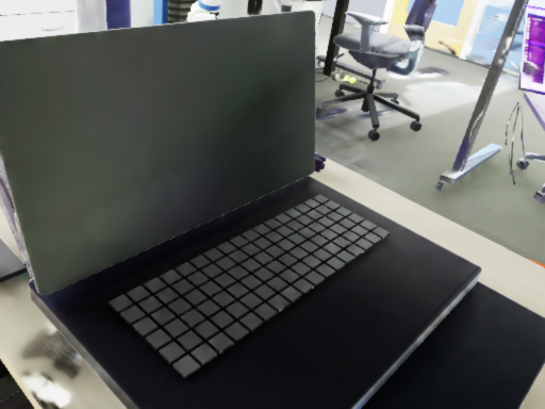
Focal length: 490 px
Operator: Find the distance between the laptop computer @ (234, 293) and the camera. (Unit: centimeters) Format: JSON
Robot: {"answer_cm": 48.5}
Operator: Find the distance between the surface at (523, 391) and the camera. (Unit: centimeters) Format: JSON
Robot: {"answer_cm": 46.6}
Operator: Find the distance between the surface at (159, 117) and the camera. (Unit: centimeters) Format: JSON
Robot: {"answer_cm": 49.0}
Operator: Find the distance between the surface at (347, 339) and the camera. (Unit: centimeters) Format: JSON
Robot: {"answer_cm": 45.8}
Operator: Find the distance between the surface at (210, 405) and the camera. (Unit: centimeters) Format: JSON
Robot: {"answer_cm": 38.3}
